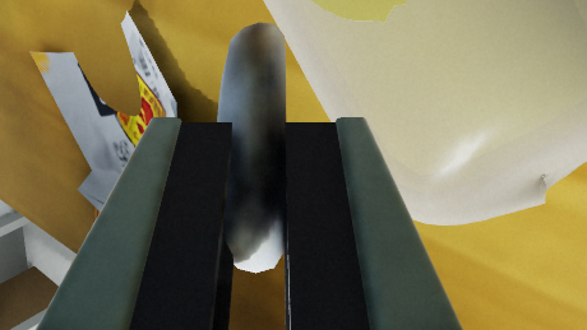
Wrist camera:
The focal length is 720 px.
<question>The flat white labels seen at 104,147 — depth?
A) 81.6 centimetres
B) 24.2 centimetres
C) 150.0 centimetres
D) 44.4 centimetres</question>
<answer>D) 44.4 centimetres</answer>
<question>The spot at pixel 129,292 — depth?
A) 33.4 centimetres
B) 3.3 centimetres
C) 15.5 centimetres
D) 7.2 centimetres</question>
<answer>D) 7.2 centimetres</answer>
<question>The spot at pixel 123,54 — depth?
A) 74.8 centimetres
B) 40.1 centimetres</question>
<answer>B) 40.1 centimetres</answer>
